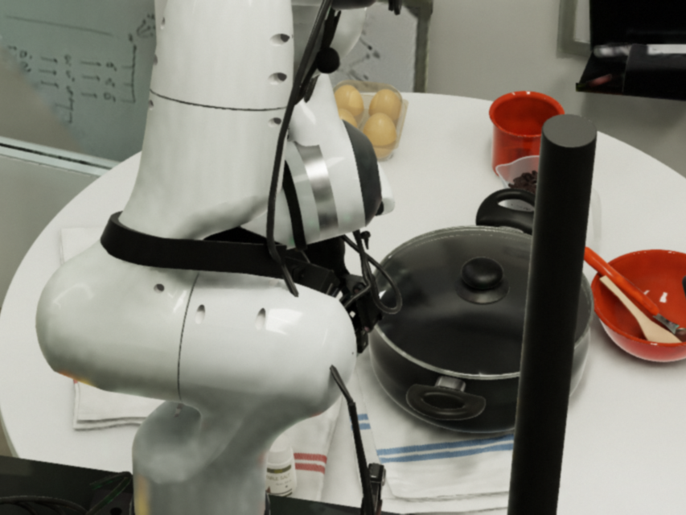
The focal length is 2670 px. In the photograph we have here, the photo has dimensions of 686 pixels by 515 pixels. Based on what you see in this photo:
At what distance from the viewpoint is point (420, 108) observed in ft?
10.886

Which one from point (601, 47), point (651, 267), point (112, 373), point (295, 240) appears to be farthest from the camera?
point (601, 47)

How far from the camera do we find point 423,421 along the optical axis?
2.892 metres

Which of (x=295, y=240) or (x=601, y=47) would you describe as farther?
(x=601, y=47)

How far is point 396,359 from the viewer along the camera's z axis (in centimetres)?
283.8

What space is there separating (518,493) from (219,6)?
0.440 m

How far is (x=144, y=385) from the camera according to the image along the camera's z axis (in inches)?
82.18

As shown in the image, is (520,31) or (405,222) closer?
(405,222)

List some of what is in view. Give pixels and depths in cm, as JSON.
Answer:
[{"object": "wooden spoon", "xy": [663, 335], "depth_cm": 297.8}]

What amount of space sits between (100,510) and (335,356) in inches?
18.79

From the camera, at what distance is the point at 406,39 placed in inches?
148.31

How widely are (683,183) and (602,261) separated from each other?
26.7 cm

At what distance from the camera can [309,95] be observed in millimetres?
2448

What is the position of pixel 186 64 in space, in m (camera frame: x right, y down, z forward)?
(-0.119, -0.146, 2.021)

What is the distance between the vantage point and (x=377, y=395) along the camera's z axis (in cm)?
292.2

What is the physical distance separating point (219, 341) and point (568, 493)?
85.1cm

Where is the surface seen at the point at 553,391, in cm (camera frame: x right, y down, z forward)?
(14.2, 9.0, 179.7)

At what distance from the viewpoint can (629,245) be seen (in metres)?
3.124
